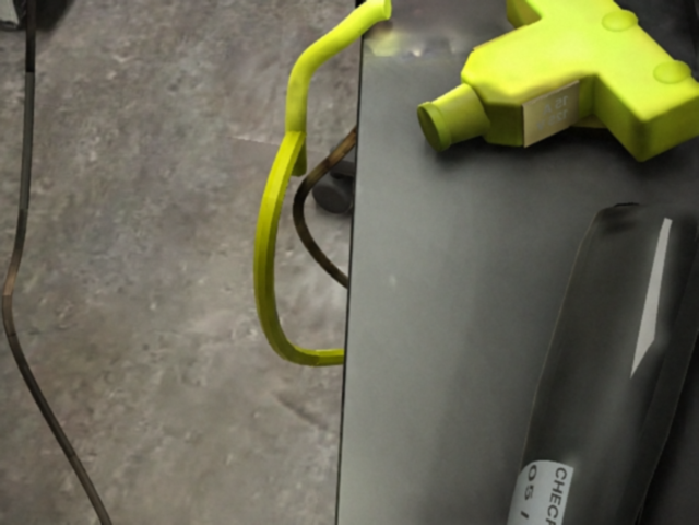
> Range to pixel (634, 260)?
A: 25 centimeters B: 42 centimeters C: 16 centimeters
B
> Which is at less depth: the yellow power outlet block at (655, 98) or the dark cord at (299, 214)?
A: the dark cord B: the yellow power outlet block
B
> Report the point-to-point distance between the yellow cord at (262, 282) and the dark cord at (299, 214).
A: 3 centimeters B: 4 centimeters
B
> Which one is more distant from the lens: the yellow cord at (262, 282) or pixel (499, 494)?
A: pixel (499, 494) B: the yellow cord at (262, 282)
B
